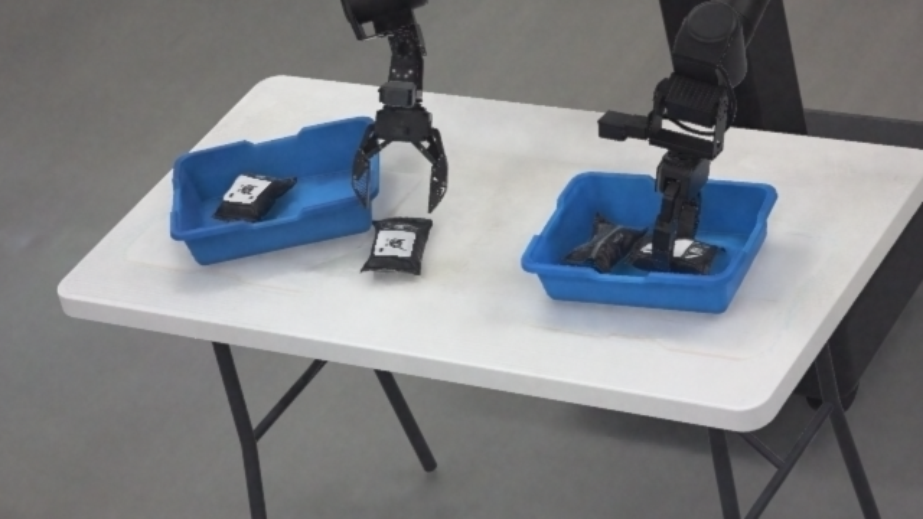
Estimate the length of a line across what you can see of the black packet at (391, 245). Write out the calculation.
Real size ≈ 7.6 cm
Endpoints: (373, 241), (423, 253)
Apparent size = √((423 − 373)² + (253 − 241)²) = 51 px
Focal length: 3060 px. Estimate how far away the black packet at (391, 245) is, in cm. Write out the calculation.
Distance from the camera = focal length × real size ÷ apparent size = 3060 × 7.6 ÷ 51 = 456.0 cm
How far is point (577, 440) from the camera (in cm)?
532.9
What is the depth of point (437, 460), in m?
5.366
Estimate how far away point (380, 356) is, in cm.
435.9
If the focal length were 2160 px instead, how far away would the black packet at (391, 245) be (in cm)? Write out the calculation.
Distance from the camera = focal length × real size ÷ apparent size = 2160 × 7.6 ÷ 51 = 321.9 cm
